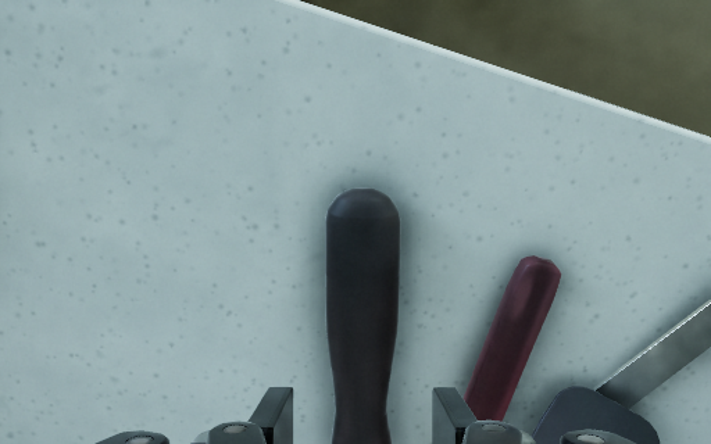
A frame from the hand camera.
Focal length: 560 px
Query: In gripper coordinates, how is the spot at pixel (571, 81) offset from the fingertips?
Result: 14.7 centimeters right, 16.1 centimeters up, 21.5 centimeters forward.
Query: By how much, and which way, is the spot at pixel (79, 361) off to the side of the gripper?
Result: 12.6 centimeters left.
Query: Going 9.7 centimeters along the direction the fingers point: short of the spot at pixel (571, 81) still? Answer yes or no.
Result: Yes.
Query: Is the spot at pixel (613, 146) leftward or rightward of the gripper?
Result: Right.
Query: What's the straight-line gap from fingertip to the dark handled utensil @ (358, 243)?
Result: 6.6 centimeters.
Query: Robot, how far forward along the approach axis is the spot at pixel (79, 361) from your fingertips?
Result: 8.4 centimeters.
